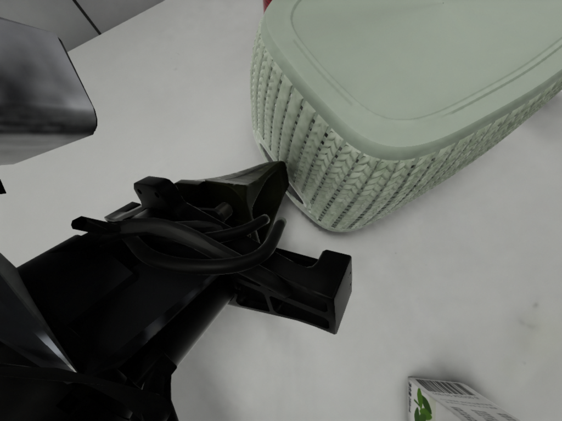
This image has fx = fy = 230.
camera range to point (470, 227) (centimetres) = 20.7
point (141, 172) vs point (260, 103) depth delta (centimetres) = 7.5
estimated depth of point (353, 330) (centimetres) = 18.7
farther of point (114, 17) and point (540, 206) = point (114, 17)
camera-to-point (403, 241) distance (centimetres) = 20.4
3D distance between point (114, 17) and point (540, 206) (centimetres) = 49.3
